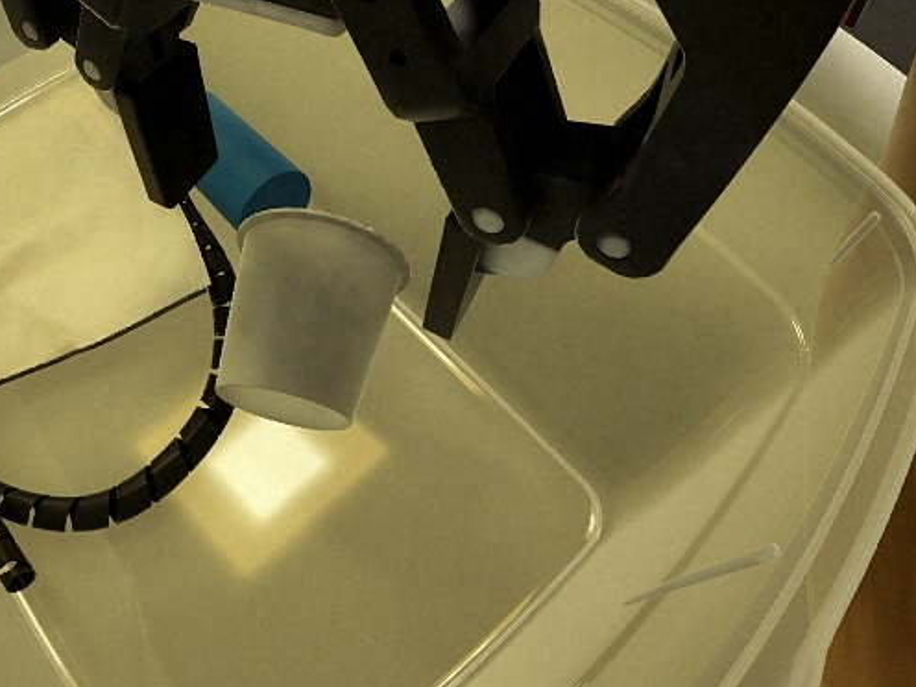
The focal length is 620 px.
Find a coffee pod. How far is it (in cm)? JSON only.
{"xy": [309, 322], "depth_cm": 14.2}
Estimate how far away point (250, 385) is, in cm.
13.8
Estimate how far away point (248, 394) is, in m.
0.145
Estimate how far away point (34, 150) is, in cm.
20.7
